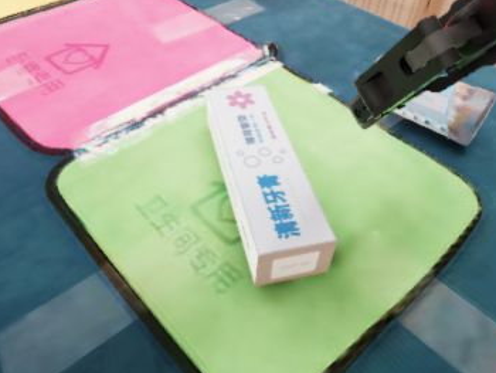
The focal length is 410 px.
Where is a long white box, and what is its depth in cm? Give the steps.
Position in the image: (248, 117)
Opposite edges: (228, 192), (304, 170)
Span in pixels = sqrt((304 - 228)**2 + (192 - 170)**2) = 79 px
Real span ~ 6.7 cm
Depth = focal length * real span / span in pixels = 410 * 6.7 / 79 = 34.8 cm
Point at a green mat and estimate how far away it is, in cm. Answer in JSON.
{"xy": [274, 355], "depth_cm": 27.2}
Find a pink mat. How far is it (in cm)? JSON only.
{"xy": [80, 80], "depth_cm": 47.0}
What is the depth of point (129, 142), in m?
0.402
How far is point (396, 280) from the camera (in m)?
0.311
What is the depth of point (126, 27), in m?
0.552
